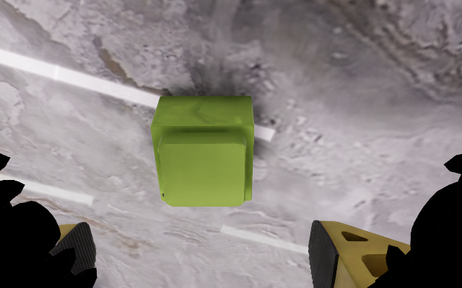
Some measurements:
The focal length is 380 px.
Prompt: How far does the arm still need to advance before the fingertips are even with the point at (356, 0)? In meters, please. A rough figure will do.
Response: 0.04 metres

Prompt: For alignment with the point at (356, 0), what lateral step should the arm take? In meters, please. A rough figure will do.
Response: Right: 0.05 metres

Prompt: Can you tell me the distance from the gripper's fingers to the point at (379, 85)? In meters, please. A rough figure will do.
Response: 0.08 metres

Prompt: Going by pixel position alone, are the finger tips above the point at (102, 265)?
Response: Yes

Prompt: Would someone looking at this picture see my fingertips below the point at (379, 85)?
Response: Yes

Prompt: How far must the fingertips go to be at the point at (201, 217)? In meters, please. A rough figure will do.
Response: 0.05 metres

